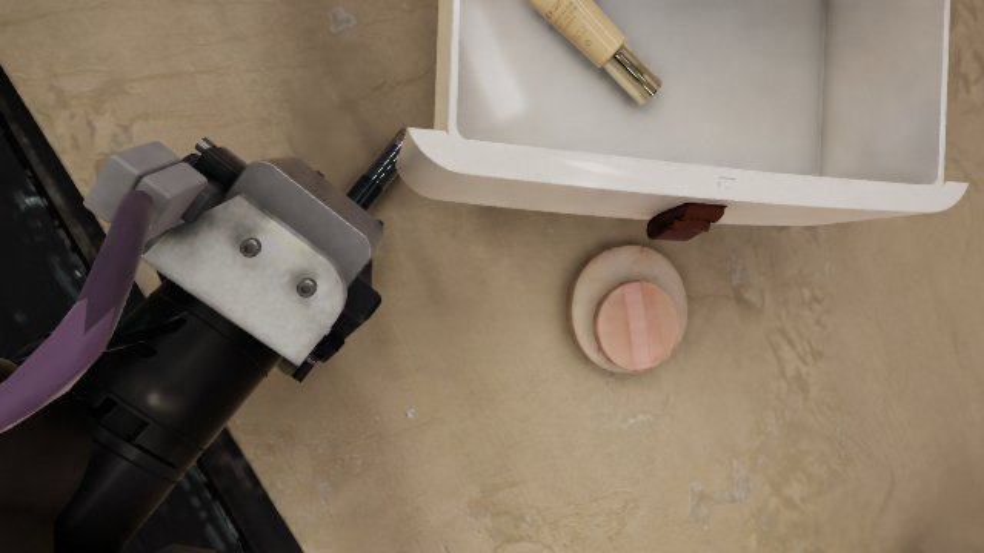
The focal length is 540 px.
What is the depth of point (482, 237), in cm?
35.8
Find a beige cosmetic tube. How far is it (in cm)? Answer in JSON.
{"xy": [605, 34], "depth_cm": 26.7}
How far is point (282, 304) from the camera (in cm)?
15.4
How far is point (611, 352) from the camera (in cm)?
35.6
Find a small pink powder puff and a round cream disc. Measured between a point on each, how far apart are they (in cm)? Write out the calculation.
Small pink powder puff: at (652, 329), depth ≈ 36.2 cm
Round cream disc: at (640, 261), depth ≈ 37.0 cm
Offset across the image ≈ 4.6 cm
Depth offset = 37.0 - 36.2 = 0.8 cm
Straight-line distance = √(offset across the image² + depth offset²) = √(4.6² + 0.8²) = 4.7 cm
